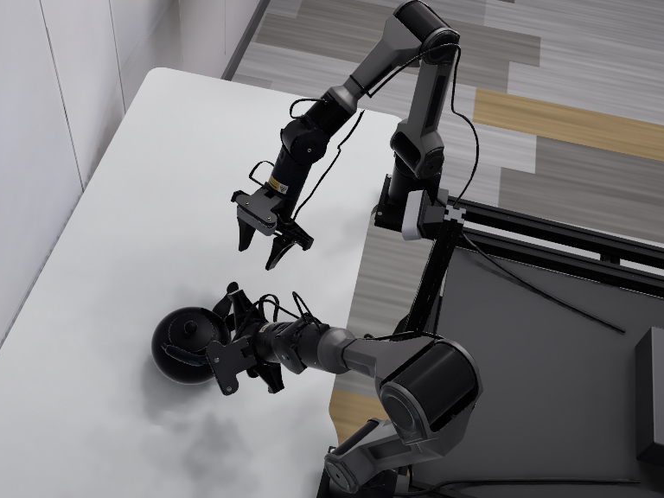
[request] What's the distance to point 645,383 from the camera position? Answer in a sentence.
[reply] The estimated depth of point 645,383 from the camera is 1.35 metres.
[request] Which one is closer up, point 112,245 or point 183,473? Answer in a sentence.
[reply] Depth-wise, of point 112,245 and point 183,473, the nearer is point 183,473.
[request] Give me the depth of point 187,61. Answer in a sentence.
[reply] The scene depth at point 187,61 is 2.34 metres.
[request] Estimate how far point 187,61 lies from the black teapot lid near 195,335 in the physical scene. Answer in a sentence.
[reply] The 3D distance between the black teapot lid near 195,335 and point 187,61 comes to 1.31 metres.
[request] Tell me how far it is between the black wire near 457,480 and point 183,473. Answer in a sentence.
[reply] The estimated distance from point 183,473 to the black wire near 457,480 is 0.43 metres.
